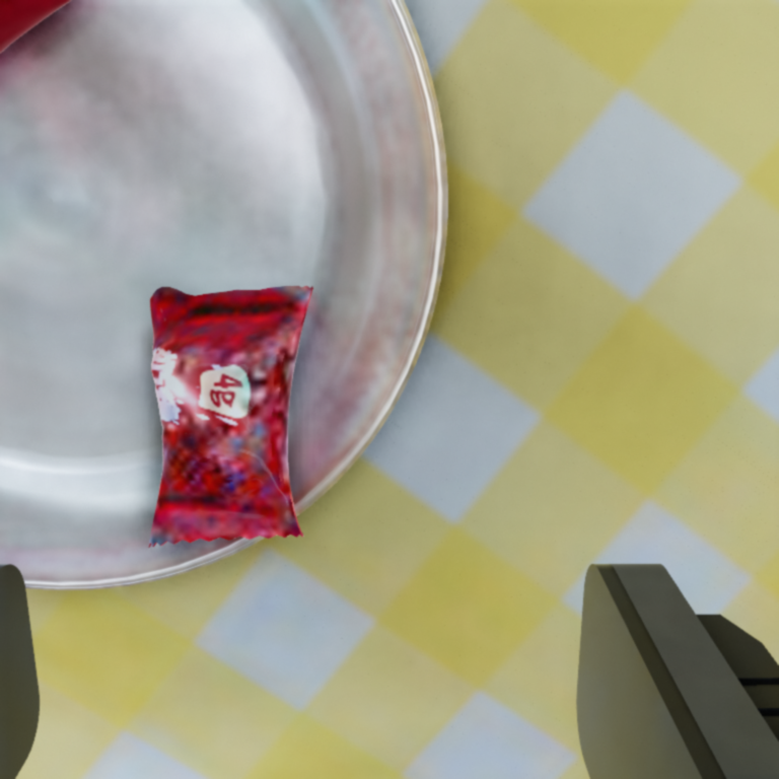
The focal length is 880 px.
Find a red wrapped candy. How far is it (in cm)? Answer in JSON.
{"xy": [239, 450], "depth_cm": 15.2}
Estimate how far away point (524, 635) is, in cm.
18.3
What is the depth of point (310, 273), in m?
0.16
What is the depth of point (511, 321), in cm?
16.3
